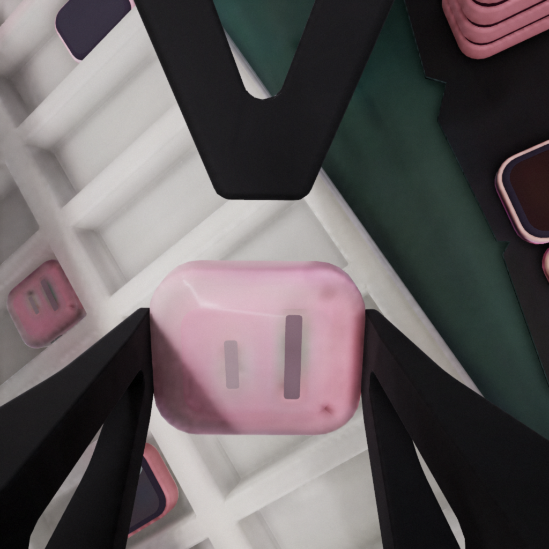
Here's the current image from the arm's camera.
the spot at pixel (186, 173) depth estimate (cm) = 28.2
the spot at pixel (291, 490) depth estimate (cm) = 23.6
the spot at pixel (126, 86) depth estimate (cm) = 29.6
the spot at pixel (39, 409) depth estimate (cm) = 7.0
